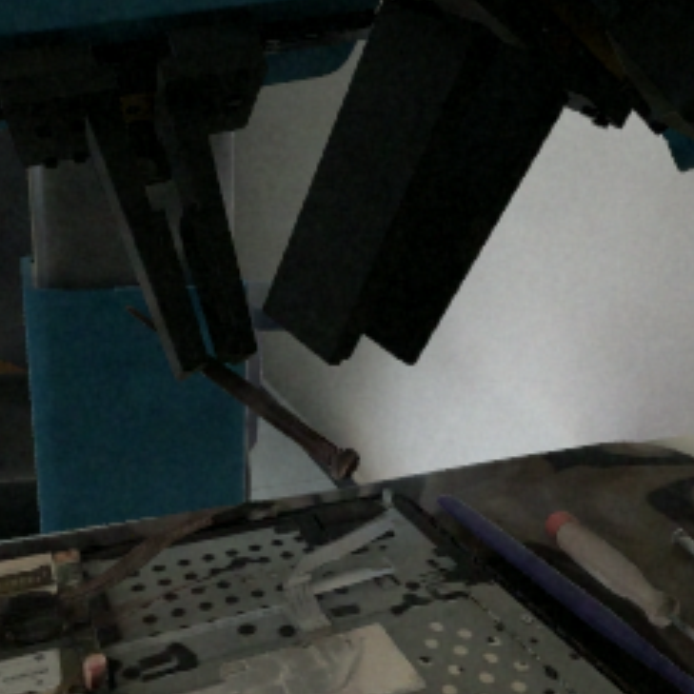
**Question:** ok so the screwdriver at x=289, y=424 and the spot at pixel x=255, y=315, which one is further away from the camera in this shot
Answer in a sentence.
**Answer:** For the screwdriver at x=289, y=424 versus the spot at pixel x=255, y=315, the deeper object is the spot at pixel x=255, y=315.

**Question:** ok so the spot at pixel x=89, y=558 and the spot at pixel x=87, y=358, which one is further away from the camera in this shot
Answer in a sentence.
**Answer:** For the spot at pixel x=89, y=558 versus the spot at pixel x=87, y=358, the deeper object is the spot at pixel x=87, y=358.

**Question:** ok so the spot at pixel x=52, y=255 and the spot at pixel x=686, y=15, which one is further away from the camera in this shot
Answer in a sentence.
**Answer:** For the spot at pixel x=52, y=255 versus the spot at pixel x=686, y=15, the deeper object is the spot at pixel x=52, y=255.

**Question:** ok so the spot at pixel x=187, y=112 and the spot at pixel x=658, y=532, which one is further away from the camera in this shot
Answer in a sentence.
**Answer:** For the spot at pixel x=187, y=112 versus the spot at pixel x=658, y=532, the deeper object is the spot at pixel x=658, y=532.

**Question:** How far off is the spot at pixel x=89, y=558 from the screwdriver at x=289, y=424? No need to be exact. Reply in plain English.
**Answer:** Straight-line distance, the screwdriver at x=289, y=424 to the spot at pixel x=89, y=558: 0.15 m.

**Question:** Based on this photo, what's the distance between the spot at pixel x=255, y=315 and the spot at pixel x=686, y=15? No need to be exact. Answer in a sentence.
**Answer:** The spot at pixel x=255, y=315 and the spot at pixel x=686, y=15 are 0.94 m apart.

